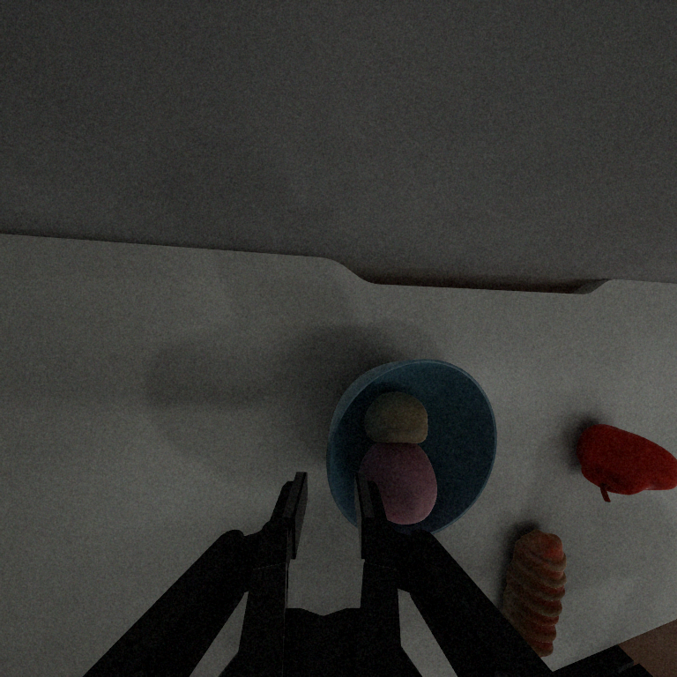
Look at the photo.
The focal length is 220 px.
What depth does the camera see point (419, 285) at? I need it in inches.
About 15.0 in.
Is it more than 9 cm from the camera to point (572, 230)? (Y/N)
Y.
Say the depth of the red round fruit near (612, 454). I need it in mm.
About 276 mm.
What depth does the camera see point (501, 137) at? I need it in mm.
82 mm, roughly.
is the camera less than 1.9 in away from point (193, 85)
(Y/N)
N.
